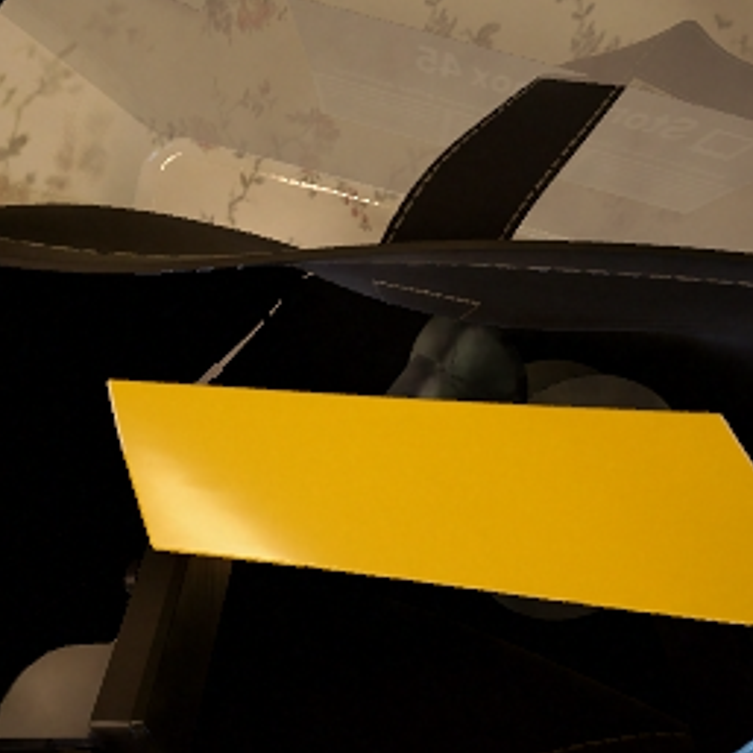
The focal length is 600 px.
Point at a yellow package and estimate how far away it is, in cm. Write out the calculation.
Location: (602, 490)
Edges: (476, 588), (499, 404)
Span in the image = √((499 − 476)² + (588 − 404)²) = 185 px
Physical span ≈ 2.2 cm
Depth = focal length × physical span ÷ span in the image = 600 × 2.2 ÷ 185 = 7.1 cm
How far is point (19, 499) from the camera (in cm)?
23.9
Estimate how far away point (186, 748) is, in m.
0.081
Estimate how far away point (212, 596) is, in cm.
9.2
